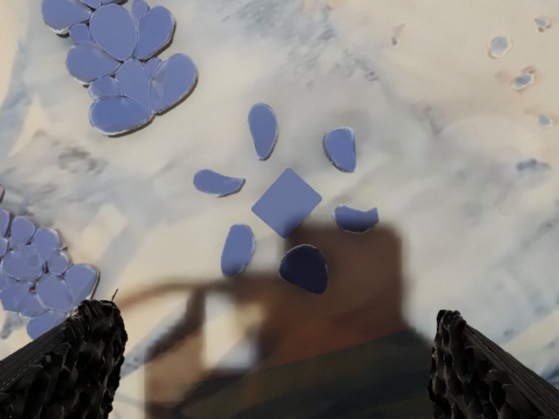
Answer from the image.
Between the surface at (286, 271) and the surface at (46, 349), what's closest to the camera? surface at (46, 349)
Camera-to-surface at (61, 30) range in centimeters? Leave out the unit. 16.8
Check whether the distance from the camera to the surface at (176, 67) is below 9 centimeters. Return a boolean. false
distance the blue petal at pixel (154, 28) and the surface at (79, 332)
Report lengths in centimeters. Leave out the unit. 12.4
From where the camera stands, is the surface at (79, 332) or the blue petal at pixel (154, 28) closer? surface at (79, 332)
Which is the far one, the surface at (166, 15) or the surface at (501, 381)? surface at (166, 15)
Judging from the image, how far is the surface at (176, 67) from the surface at (501, 381) in centimeters? Leave out the unit. 14.6
